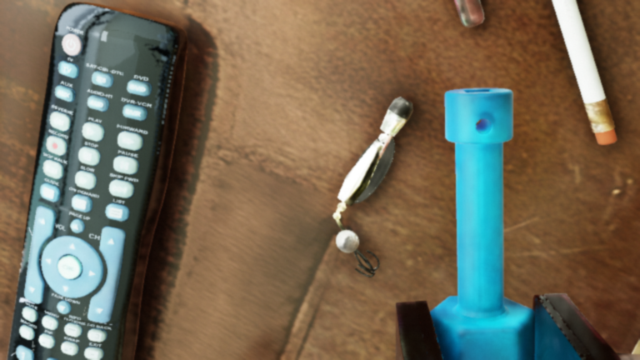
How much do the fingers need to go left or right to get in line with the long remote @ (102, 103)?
For the long remote: 0.117 m to the left.
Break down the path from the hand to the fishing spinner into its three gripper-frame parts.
About 0.008 m to the left, 0.036 m up and 0.119 m forward.
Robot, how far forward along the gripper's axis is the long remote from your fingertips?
Roughly 0.116 m.
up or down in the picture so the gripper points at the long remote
Shift up, then it points at the long remote.
